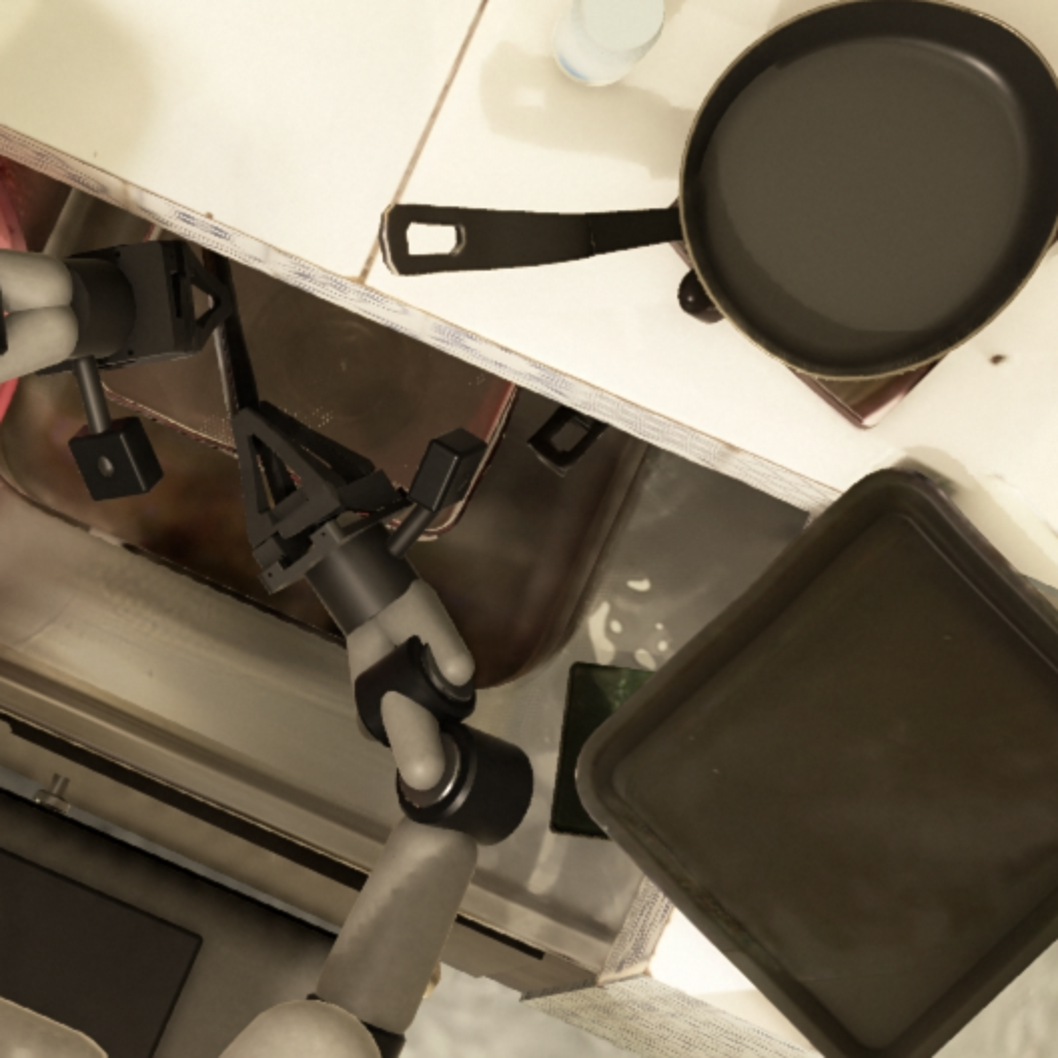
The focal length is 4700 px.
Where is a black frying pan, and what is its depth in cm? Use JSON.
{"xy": [868, 249], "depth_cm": 250.0}
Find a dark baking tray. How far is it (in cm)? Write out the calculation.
Location: (912, 798)
Edges: (725, 609), (1049, 947)
Size in the image = √((1049 - 725)² + (947 - 609)²) = 468 px
True size ≈ 24.5 cm
Depth = focal length · true size / size in the image = 4700 · 24.5 / 468 = 246.0 cm
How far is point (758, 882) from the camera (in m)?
2.49
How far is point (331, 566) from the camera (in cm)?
278.0
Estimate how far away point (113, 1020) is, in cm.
349.2
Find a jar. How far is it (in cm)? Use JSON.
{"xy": [592, 65], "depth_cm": 249.3}
